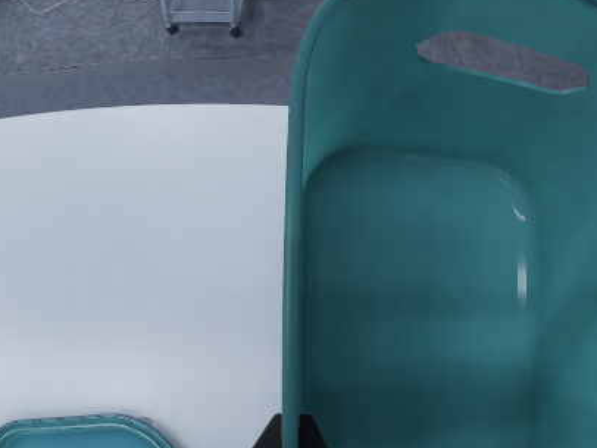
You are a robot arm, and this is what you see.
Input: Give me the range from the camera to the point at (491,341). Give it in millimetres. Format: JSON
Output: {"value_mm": 218}
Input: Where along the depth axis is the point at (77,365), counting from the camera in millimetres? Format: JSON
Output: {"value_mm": 259}
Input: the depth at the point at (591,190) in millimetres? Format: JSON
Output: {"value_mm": 175}
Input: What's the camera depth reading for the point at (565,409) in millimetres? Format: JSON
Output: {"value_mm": 175}
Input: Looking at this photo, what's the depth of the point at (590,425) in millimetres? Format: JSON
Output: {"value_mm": 154}
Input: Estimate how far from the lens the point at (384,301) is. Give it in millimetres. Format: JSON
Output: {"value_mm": 217}
